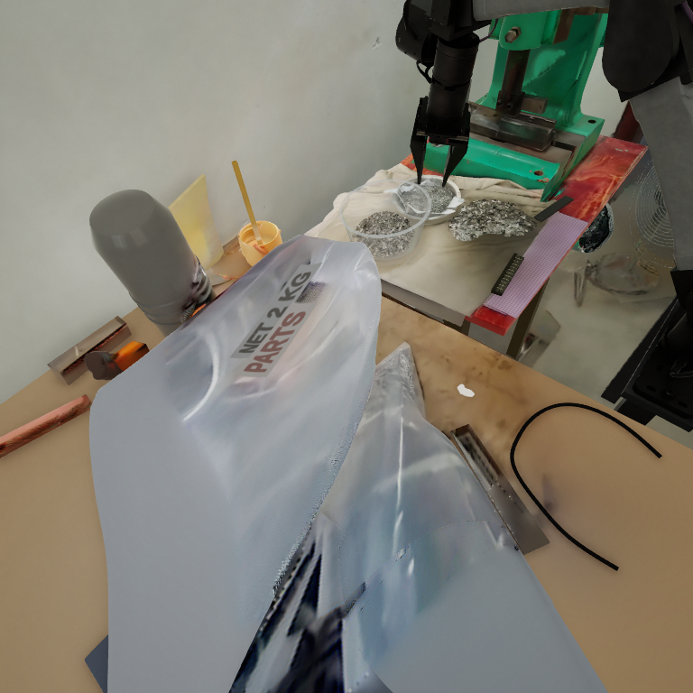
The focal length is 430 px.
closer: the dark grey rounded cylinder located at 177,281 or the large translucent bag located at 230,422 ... large translucent bag
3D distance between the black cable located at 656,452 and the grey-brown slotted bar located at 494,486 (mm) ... 181
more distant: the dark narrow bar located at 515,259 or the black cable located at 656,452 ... dark narrow bar
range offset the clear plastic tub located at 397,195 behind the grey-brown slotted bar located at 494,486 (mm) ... 303
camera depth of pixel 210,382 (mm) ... 501
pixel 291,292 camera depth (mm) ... 534
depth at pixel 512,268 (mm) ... 671
